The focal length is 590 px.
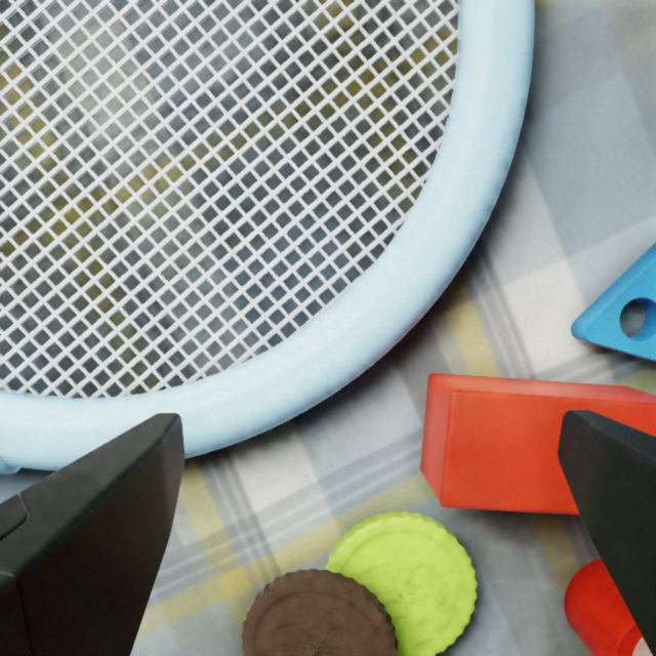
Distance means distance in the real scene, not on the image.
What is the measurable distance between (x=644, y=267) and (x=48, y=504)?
0.16m

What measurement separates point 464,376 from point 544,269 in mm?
39

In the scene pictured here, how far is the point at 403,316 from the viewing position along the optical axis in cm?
15.2

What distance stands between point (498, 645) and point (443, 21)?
0.18m

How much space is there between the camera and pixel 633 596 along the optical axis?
0.291 feet

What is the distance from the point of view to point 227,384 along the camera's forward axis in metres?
0.15

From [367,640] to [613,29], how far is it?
0.18 m

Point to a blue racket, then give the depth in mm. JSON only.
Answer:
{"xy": [372, 322], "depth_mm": 151}

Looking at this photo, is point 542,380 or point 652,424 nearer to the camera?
point 652,424

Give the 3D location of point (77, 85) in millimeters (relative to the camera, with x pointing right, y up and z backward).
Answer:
(-68, 66, -162)

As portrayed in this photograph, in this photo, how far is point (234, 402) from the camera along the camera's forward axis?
15.1cm

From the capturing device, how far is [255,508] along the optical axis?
0.567 ft

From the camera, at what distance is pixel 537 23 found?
0.17m

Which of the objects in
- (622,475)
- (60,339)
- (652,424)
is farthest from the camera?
(60,339)

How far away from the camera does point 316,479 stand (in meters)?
0.17

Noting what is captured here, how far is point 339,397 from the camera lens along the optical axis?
17.1 cm

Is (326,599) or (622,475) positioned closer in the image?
(622,475)

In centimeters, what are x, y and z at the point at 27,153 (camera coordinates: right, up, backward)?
(-7.7, 4.5, -15.2)
